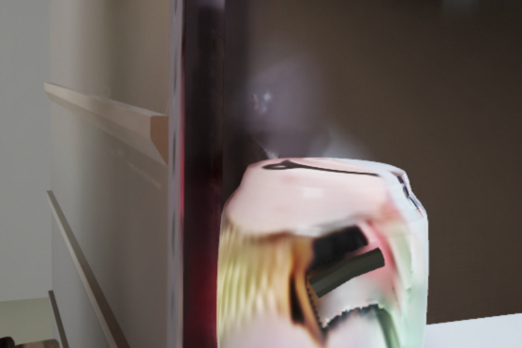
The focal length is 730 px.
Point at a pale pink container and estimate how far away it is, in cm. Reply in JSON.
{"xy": [365, 277], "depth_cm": 35.1}
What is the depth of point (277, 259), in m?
0.352
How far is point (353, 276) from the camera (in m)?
0.347
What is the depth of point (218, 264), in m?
0.391
